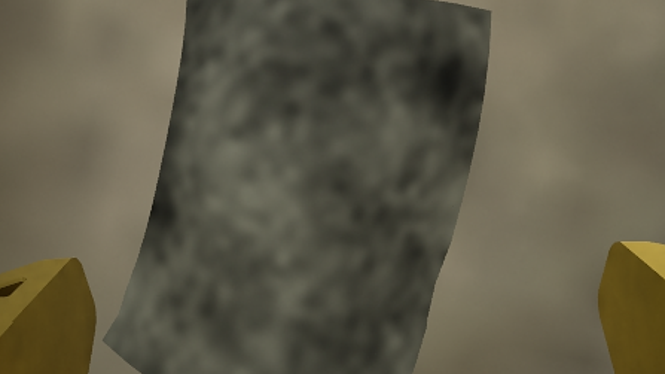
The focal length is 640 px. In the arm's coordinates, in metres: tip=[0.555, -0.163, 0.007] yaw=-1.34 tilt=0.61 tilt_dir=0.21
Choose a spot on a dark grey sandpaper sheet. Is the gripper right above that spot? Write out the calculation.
Dark grey sandpaper sheet: at (292, 173)
Spot straight below the gripper: (340, 261)
Error right in the picture ≈ -0.008 m
Error up in the picture ≈ 0.015 m
Picture right, in the arm's axes = (cos(yaw), sin(yaw)) = (cos(-1.34), sin(-1.34)) = (0.229, -0.973)
Picture up, in the arm's axes = (-sin(yaw), cos(yaw)) = (0.973, 0.229)
Move = error right × picture right + error up × picture up = -0.008 × (0.229, -0.973) + 0.015 × (0.973, 0.229) = (0.013, 0.011) m
New position = tip + move = (0.555, -0.163) + (0.013, 0.011) = (0.568, -0.152) m
Distance to move = √(0.013² + 0.011²) = 0.017 m
Lined up (within 0.02 m)? 0.017 < 0.02, so yes
